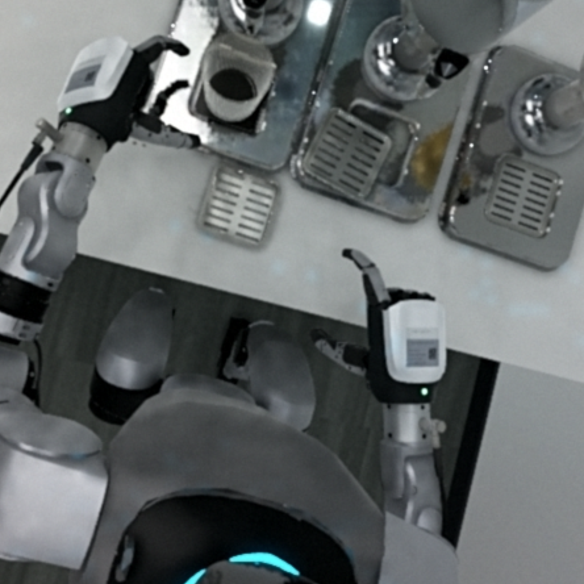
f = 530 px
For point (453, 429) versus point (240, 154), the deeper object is point (453, 429).
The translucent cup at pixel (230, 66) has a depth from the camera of 70.0 cm.
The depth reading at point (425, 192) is 76.3 cm.
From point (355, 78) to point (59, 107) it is 40.2 cm.
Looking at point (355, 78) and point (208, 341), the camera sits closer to point (355, 78).
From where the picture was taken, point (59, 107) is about 55.2 cm away.
